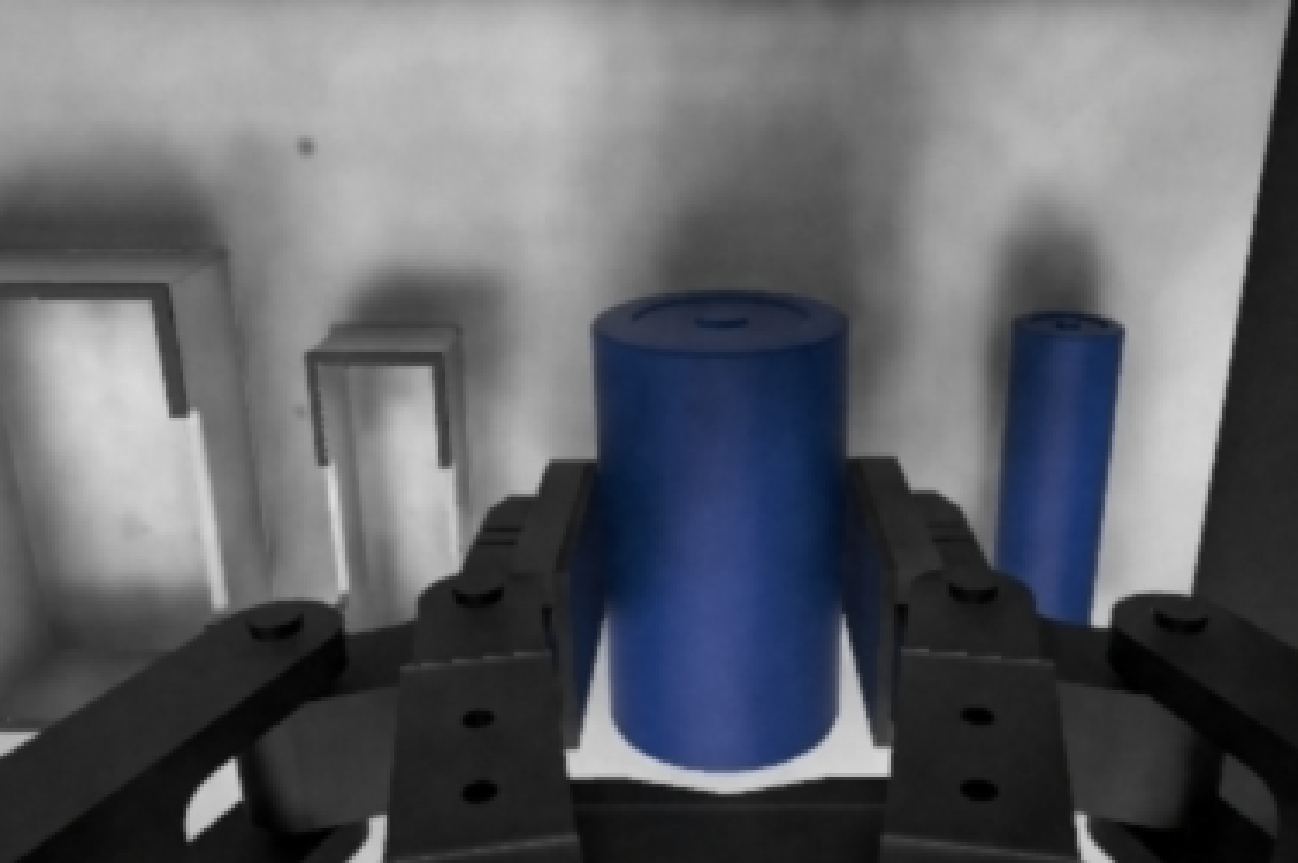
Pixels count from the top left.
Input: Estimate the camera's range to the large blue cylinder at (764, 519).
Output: I'd say 5.7 in.
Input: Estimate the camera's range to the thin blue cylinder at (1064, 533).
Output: I'd say 6.4 in.
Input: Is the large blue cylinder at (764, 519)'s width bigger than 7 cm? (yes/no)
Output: No
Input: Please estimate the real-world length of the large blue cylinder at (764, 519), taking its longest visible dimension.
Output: 2.5 in or so.
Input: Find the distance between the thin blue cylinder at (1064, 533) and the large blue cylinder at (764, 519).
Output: The distance is about 1.8 in.
